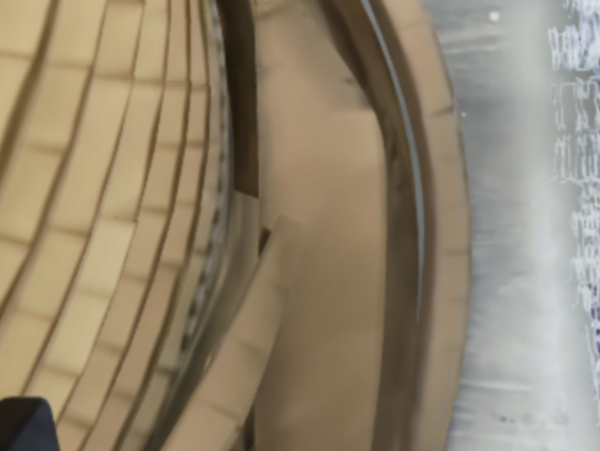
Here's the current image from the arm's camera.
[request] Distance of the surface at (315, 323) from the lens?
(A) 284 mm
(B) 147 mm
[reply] (A) 284 mm
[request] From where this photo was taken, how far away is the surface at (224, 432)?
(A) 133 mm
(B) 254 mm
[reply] (B) 254 mm
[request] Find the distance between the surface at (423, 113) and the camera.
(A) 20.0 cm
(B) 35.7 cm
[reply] (B) 35.7 cm
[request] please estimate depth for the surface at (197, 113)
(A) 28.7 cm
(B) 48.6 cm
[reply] (A) 28.7 cm
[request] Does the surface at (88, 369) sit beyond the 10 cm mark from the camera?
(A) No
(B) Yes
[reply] (B) Yes
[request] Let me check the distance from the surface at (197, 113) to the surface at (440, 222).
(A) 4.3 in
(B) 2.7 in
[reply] (A) 4.3 in
